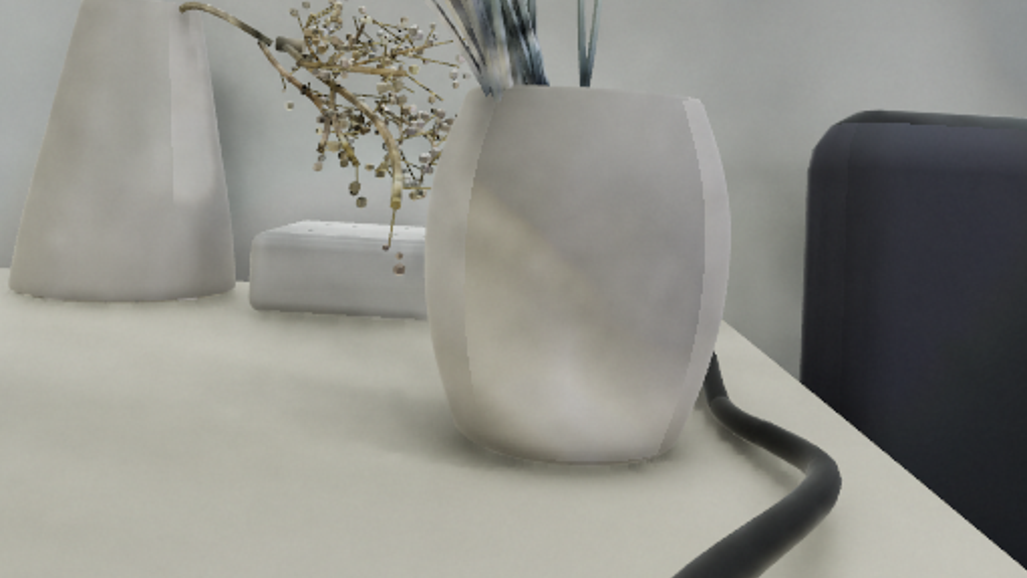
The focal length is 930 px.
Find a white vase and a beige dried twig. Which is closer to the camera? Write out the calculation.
White vase: pixel (524, 272), depth ≈ 19.0 cm
Beige dried twig: pixel (393, 160), depth ≈ 29.0 cm
Comparison: 19.0 < 29.0
Answer: white vase
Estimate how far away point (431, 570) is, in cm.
14.5
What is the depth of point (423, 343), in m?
0.321
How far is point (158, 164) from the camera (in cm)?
37.5
